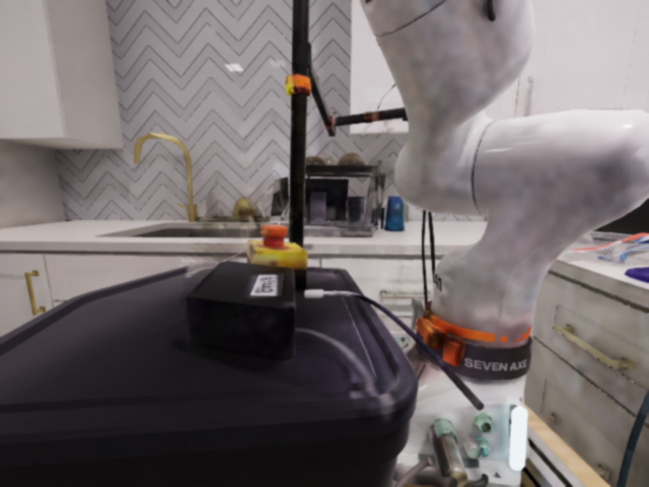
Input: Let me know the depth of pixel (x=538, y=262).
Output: 290 millimetres
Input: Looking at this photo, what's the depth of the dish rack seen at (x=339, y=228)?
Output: 1122 millimetres
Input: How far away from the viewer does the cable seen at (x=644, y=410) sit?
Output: 413 millimetres
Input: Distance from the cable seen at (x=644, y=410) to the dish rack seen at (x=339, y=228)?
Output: 866 millimetres
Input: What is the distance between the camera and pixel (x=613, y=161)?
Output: 226 millimetres
